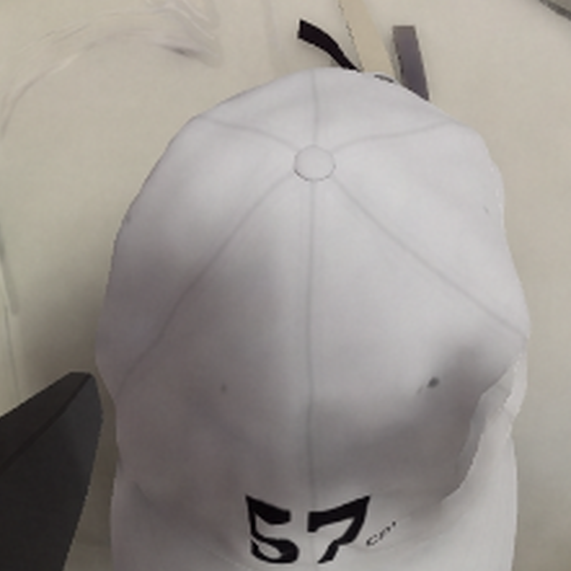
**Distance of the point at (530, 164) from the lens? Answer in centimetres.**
Depth: 33.0 cm.

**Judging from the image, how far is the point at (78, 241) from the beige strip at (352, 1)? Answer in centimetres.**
Around 25.2 cm.

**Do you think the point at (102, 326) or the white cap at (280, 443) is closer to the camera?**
The white cap at (280, 443) is closer.

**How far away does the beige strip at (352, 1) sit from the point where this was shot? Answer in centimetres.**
37.7 cm.

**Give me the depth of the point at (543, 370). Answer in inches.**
About 11.3 in from the camera.

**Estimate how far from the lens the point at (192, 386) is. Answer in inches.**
Close to 6.1 in.

